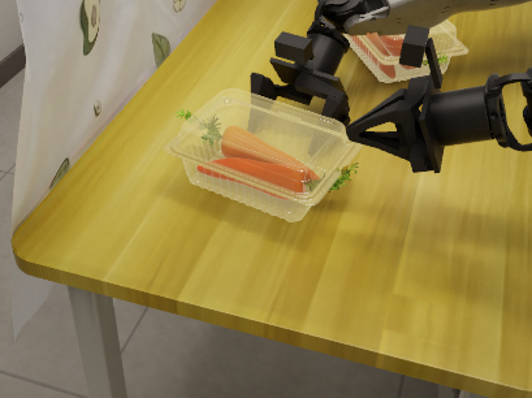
[request] distance from camera to the clear plastic box located at (232, 134)? Measure in millimetres.
[reply] It's roughly 867 millimetres from the lens.
[request] What is the maximum extent of the clear plastic box located at (232, 134)? Measure in millimetres.
[reply] That's around 196 millimetres.
[request] Across, is the clear plastic box located at (232, 134) bigger than 60 millimetres? True or false?
[reply] true
